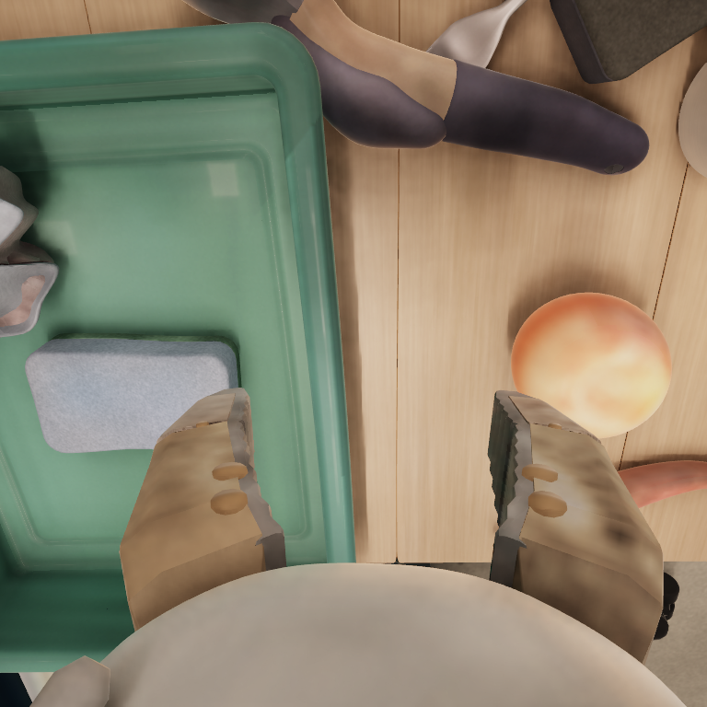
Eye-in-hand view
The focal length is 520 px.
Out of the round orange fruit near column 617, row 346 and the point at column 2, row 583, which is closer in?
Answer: the round orange fruit near column 617, row 346
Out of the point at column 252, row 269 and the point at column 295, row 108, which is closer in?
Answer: the point at column 295, row 108
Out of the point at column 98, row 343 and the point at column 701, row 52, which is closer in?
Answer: the point at column 701, row 52
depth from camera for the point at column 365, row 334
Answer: 12.1 inches
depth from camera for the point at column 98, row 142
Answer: 10.4 inches
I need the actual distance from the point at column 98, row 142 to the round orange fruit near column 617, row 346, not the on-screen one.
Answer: 10.6 inches
